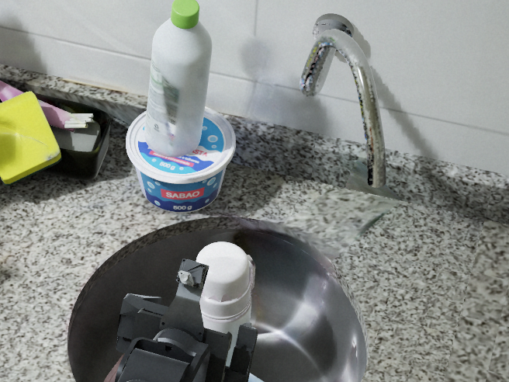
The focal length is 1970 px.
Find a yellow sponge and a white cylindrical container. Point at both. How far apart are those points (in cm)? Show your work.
Yellow sponge: pixel (11, 144), depth: about 220.5 cm
White cylindrical container: pixel (183, 130), depth: about 216.2 cm
Gap across the image: about 19.4 cm
Depth gap = 220.5 - 216.2 = 4.3 cm
Straight-line distance = sqrt(gap across the image^2 + depth gap^2) = sqrt(19.4^2 + 4.3^2) = 19.9 cm
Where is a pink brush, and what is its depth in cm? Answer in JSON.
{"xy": [61, 120], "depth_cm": 225.9}
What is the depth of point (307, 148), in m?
2.239
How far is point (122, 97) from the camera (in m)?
2.275
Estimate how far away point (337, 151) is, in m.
2.230
